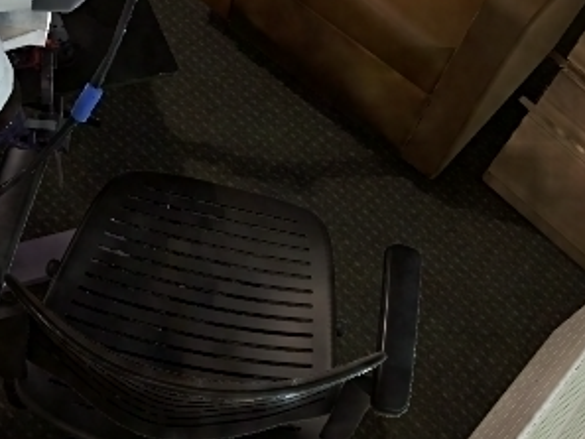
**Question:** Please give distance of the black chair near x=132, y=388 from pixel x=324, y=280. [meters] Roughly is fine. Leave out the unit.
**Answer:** 0.4

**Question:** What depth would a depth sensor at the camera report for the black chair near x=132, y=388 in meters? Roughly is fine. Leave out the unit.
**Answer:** 1.1

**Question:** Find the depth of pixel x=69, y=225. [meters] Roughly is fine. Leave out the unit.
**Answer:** 1.9

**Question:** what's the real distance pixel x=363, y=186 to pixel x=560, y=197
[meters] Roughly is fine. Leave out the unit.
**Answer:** 0.5

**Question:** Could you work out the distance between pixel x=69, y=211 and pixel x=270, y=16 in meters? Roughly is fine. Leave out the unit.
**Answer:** 0.7

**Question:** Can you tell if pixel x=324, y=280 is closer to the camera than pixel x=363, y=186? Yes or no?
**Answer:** yes

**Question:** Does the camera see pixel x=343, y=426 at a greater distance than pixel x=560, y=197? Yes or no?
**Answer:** no

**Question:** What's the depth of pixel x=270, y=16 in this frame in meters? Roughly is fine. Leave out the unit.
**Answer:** 2.1

